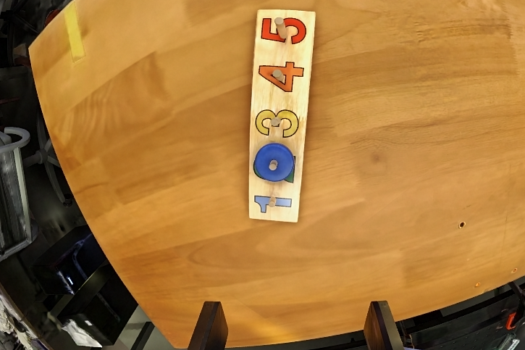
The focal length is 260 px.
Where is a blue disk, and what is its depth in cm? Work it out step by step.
Pixel: (273, 175)
Edge pixels: (254, 162), (294, 162)
Size in pixels = 294 − 254 = 40 px
Actual size ≈ 3.8 cm
Depth = focal length × actual size / size in pixels = 260 × 3.8 / 40 = 24.7 cm
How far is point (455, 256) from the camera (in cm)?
31.3
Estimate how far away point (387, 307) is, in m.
0.096
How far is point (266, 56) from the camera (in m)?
0.215
